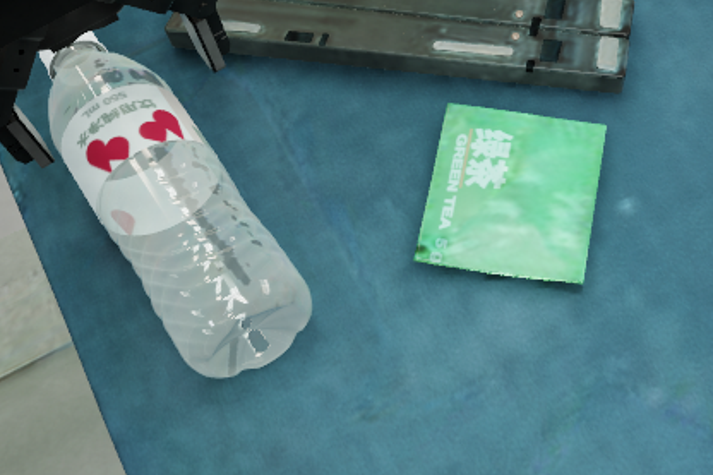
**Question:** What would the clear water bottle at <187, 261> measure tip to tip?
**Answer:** 19.3 centimeters

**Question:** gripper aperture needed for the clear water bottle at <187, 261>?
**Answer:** 6.3 centimeters

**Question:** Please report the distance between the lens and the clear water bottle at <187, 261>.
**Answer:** 39.8 centimeters

